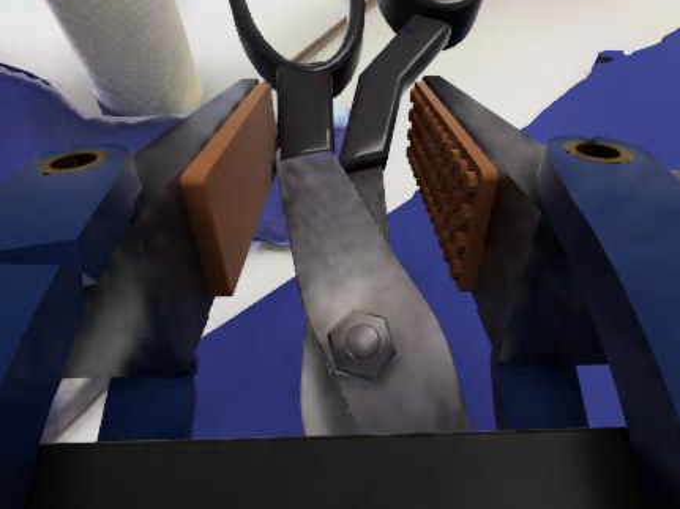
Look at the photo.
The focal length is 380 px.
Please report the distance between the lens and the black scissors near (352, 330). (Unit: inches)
About 2.6in.
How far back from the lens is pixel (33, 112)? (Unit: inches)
About 9.2in.
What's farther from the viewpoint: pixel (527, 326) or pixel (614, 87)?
Pixel (614, 87).
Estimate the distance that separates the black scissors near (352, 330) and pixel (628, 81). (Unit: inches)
About 13.1in.
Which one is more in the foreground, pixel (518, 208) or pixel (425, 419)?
Pixel (518, 208).
